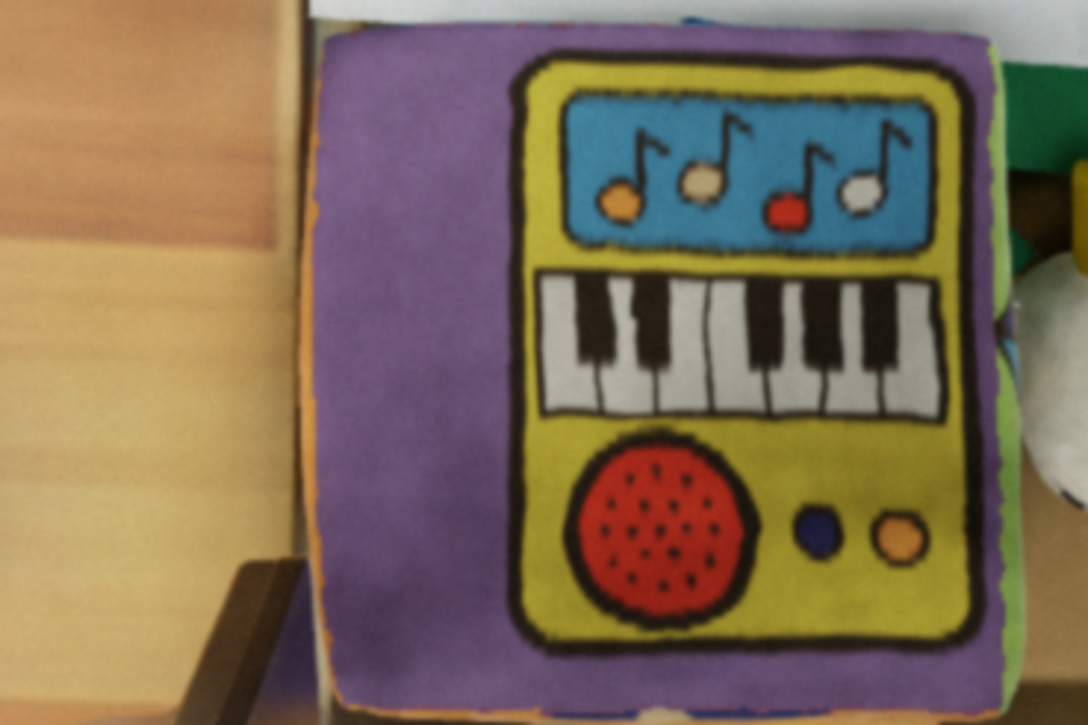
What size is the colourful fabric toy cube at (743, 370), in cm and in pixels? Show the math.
Real size ≈ 7.8 cm
Edges: (301, 374), (1020, 368)
Size in pixels = √((1020 - 301)² + (374 - 368)²) = 719 px
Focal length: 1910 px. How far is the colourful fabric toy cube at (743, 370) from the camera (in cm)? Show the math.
Distance from the camera = focal length · real size / size in pixels = 1910 · 7.8 / 719 = 20.7 cm
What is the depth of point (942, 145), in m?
0.207
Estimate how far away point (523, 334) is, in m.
0.209
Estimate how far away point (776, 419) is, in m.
0.206
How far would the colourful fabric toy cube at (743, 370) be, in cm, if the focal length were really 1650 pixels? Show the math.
Distance from the camera = focal length · real size / size in pixels = 1650 · 7.8 / 719 = 17.9 cm
